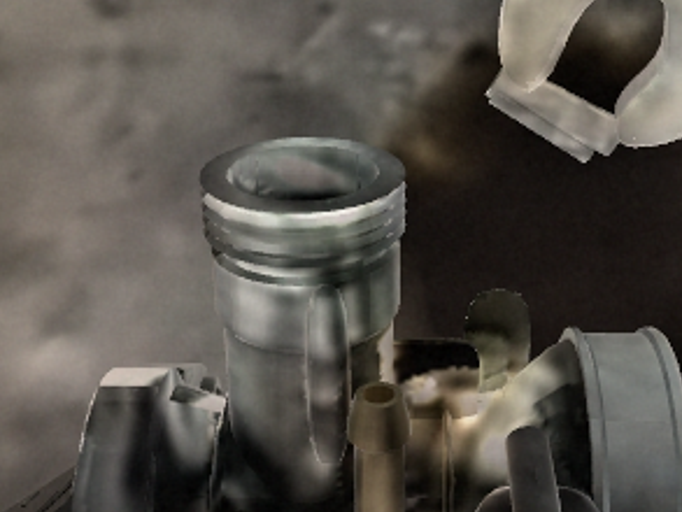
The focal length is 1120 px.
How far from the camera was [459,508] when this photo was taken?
5.30 inches

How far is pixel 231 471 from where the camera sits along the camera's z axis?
137 mm

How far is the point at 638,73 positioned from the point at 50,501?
11.1cm

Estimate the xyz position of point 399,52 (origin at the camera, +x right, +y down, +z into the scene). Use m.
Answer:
(0.009, -0.033, 0.179)

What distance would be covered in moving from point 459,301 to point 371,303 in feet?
0.269

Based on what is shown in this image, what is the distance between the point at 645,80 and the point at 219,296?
0.267 ft

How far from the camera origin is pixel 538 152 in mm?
188

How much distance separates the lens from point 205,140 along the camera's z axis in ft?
0.589

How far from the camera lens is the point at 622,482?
4.93 inches

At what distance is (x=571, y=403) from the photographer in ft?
0.433

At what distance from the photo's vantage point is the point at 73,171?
0.543 feet

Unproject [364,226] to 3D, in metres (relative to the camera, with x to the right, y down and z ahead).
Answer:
(0.003, -0.003, 0.121)

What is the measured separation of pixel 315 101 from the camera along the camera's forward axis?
18.4 centimetres

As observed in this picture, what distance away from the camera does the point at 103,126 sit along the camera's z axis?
165 millimetres

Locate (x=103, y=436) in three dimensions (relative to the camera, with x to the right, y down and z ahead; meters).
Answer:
(-0.028, 0.022, 0.136)

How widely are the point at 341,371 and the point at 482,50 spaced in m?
0.074
